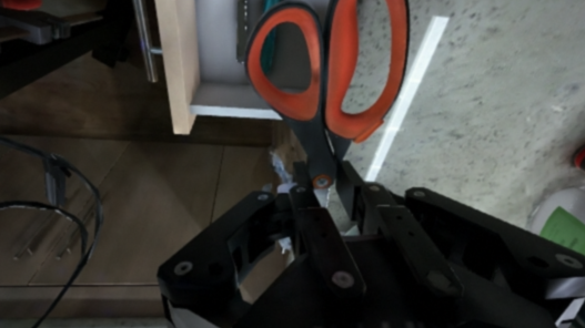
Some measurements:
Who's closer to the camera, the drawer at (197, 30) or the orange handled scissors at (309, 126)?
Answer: orange handled scissors
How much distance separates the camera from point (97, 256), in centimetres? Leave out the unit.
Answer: 66.6
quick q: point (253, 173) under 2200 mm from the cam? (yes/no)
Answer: yes
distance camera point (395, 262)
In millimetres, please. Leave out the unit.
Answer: 86
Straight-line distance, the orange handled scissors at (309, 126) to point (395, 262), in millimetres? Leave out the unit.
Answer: 75
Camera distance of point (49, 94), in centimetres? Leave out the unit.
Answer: 101.4
